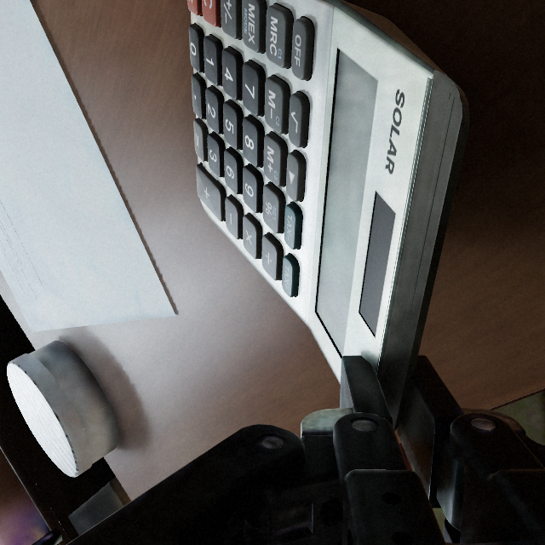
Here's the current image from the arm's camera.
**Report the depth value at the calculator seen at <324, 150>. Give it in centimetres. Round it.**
17 centimeters

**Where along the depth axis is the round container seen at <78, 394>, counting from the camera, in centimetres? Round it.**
49 centimeters

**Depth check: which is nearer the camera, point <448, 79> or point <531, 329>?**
point <448, 79>

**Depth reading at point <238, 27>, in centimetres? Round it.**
19 centimeters

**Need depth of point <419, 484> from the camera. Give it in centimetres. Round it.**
10 centimeters

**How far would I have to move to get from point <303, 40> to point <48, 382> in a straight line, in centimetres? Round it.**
40 centimeters

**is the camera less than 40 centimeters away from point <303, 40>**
yes

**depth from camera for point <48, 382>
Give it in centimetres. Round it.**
48 centimeters

